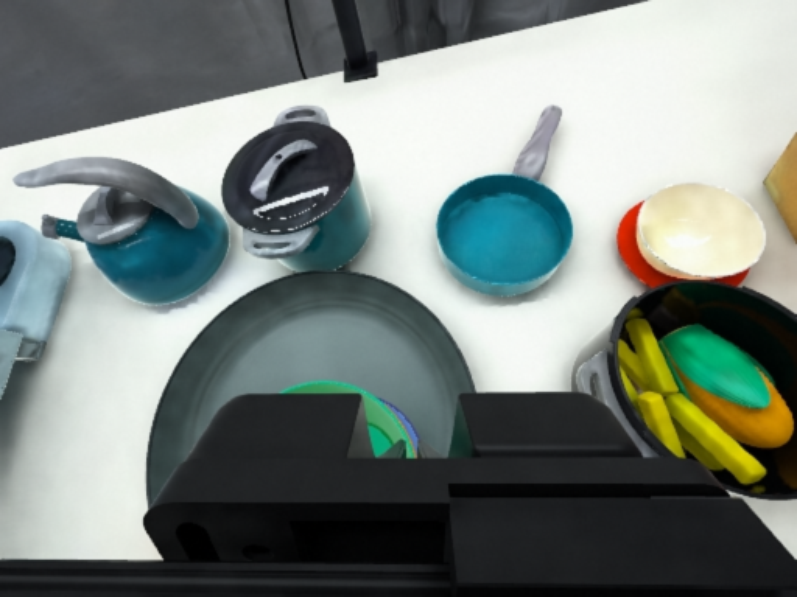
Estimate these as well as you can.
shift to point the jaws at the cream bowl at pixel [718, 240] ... right by 9.8 inches; up by 1.5 inches
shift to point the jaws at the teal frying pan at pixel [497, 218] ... right by 3.3 inches; up by 1.6 inches
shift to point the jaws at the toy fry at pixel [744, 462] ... right by 6.9 inches; down by 1.3 inches
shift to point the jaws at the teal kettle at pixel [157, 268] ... left by 8.8 inches; up by 0.3 inches
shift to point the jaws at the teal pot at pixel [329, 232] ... left by 2.6 inches; up by 1.7 inches
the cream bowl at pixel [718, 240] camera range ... 11.2 inches
